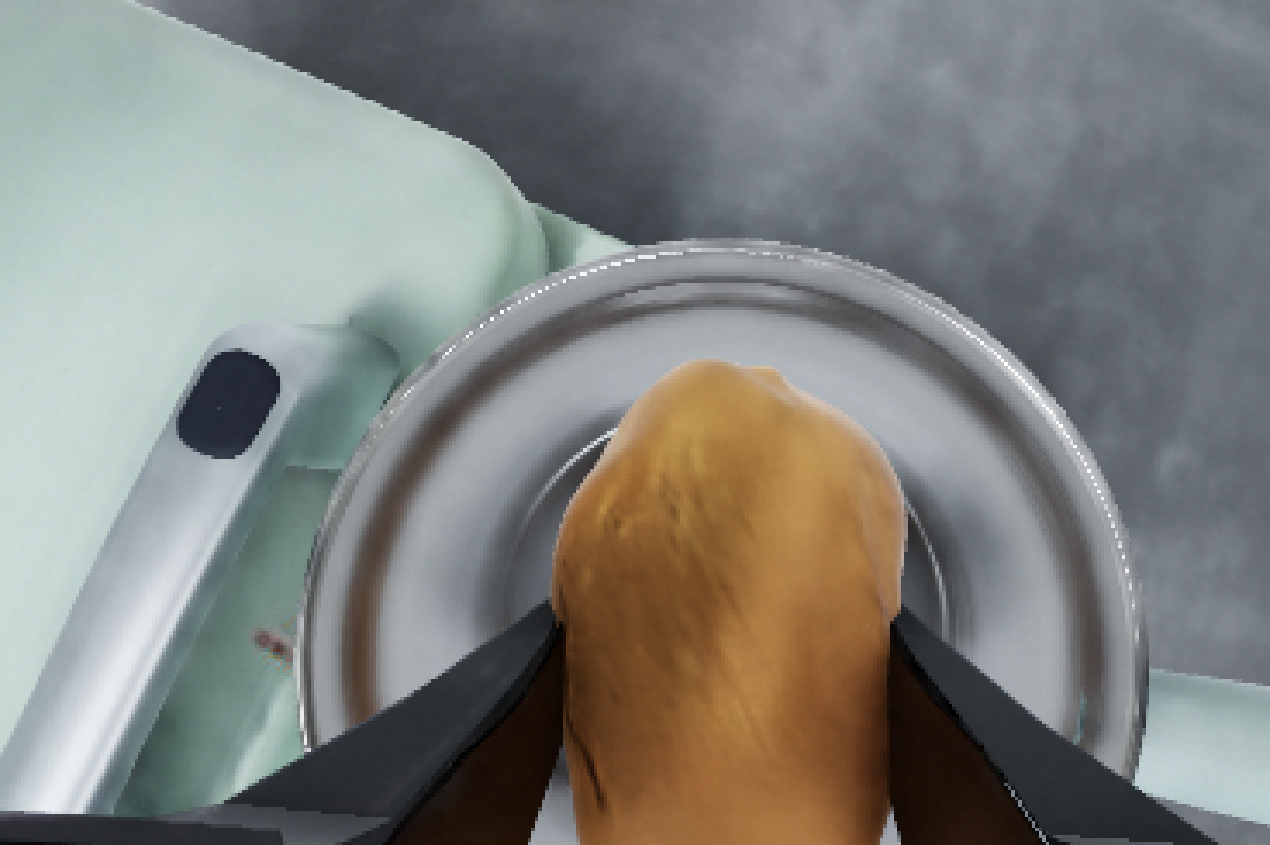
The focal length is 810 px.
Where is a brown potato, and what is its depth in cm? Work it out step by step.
Pixel: (754, 581)
Endpoints: (566, 652), (886, 672)
Span in pixels = sqrt((886 - 566)^2 + (672 - 652)^2) = 321 px
Actual span ≈ 4.4 cm
Distance from the camera = focal length * actual span / span in pixels = 810 * 4.4 / 321 = 11.1 cm
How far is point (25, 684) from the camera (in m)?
0.20
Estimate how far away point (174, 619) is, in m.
0.17
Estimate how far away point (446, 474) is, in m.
0.18
